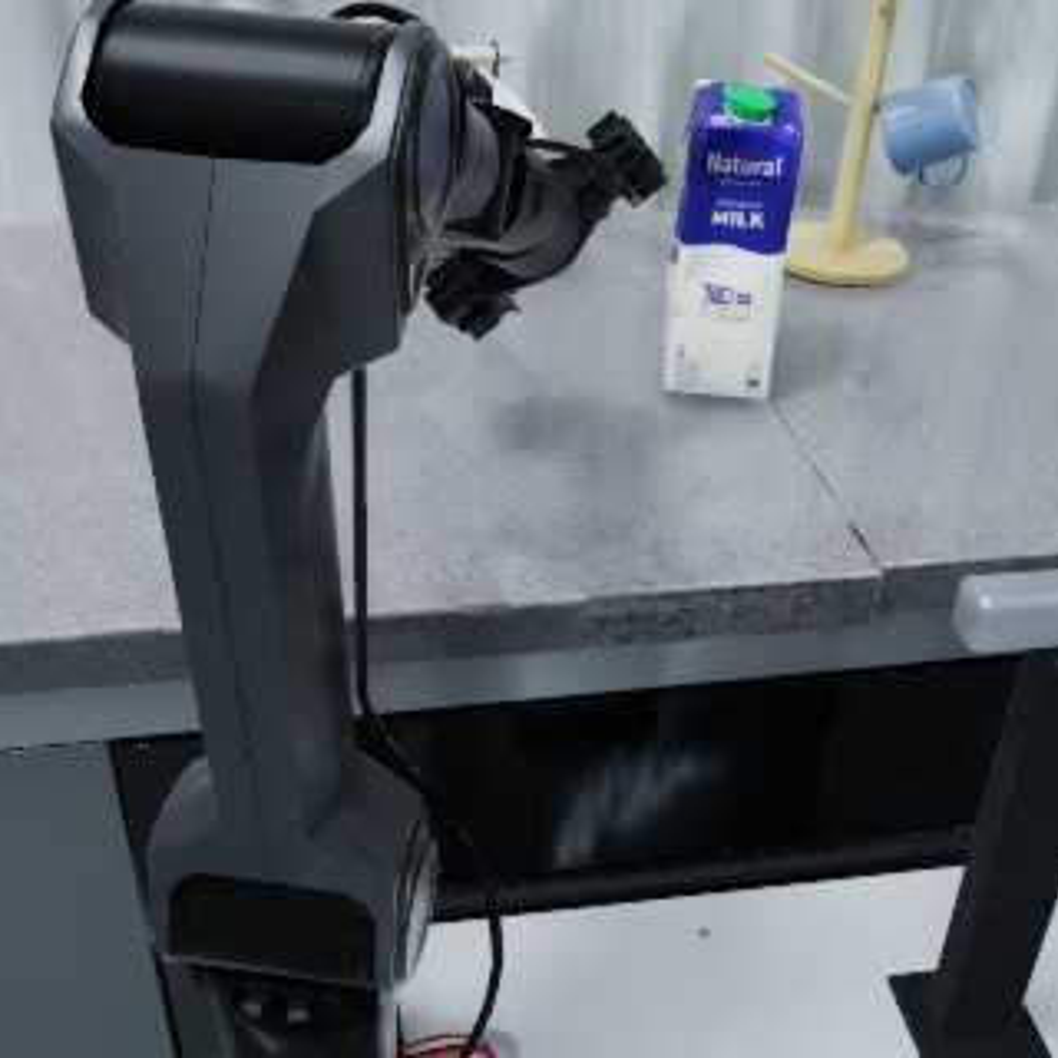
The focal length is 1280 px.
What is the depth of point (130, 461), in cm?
81.2
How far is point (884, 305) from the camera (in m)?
1.090
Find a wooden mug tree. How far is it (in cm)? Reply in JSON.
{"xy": [864, 252], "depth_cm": 115.4}
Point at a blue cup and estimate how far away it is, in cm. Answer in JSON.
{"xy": [914, 123], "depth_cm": 105.5}
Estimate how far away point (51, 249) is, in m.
1.110
